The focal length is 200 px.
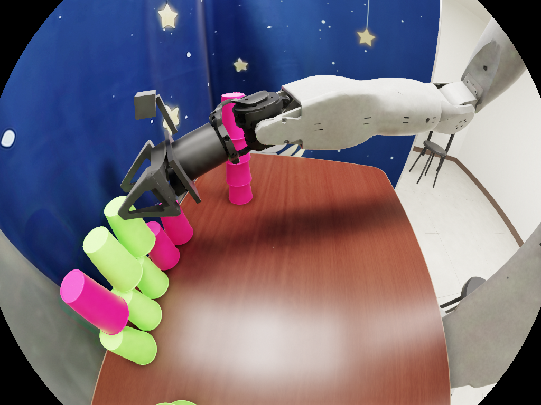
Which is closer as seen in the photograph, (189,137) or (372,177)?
(189,137)

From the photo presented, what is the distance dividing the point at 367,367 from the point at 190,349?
26.7 cm

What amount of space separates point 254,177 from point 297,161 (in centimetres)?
16.2

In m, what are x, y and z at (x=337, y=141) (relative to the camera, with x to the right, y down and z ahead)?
(0.090, -0.082, 0.251)

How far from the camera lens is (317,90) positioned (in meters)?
0.213

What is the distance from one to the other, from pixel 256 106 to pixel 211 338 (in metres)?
0.330

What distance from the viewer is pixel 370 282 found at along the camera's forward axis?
0.317 m

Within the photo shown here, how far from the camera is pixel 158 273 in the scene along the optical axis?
28.3cm

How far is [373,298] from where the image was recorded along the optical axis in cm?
29.2

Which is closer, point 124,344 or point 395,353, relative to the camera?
point 124,344

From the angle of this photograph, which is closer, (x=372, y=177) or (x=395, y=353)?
(x=395, y=353)

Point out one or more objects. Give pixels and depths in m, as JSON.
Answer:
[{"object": "pink cup", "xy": [246, 196], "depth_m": 0.465}]

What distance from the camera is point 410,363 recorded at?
18.9 cm

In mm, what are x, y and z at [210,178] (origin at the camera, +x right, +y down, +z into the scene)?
(-171, -69, 551)

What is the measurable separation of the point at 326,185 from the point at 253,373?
0.471 meters

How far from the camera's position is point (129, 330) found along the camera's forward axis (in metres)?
0.181

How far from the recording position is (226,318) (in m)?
0.271

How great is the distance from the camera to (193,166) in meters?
0.217
